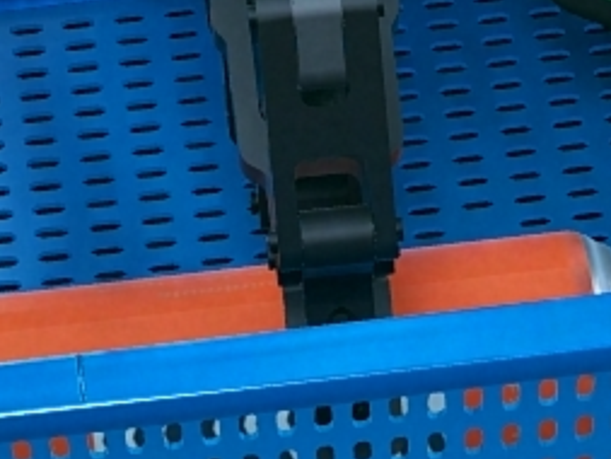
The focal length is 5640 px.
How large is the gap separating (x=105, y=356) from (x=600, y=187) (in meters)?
0.201

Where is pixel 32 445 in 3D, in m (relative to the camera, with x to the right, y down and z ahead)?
(-0.055, 0.044, 1.139)

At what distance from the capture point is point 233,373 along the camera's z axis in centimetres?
110.5

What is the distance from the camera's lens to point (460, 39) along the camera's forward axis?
131.4 centimetres

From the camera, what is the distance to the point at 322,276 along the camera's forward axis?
114.8 centimetres

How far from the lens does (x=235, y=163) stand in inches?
50.76

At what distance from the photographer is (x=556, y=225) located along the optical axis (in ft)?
4.165

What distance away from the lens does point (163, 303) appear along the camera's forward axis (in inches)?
46.49

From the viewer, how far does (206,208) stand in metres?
1.280

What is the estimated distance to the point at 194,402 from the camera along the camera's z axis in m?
1.103

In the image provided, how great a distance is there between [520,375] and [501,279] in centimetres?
7.5

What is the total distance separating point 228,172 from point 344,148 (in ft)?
0.533

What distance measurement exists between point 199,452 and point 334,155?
6.7 cm

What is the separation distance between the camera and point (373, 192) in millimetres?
1130

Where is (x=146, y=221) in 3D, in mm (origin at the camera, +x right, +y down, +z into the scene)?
(-36, -2, 1286)

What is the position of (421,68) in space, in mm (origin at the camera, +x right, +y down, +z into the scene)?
(27, -37, 1308)
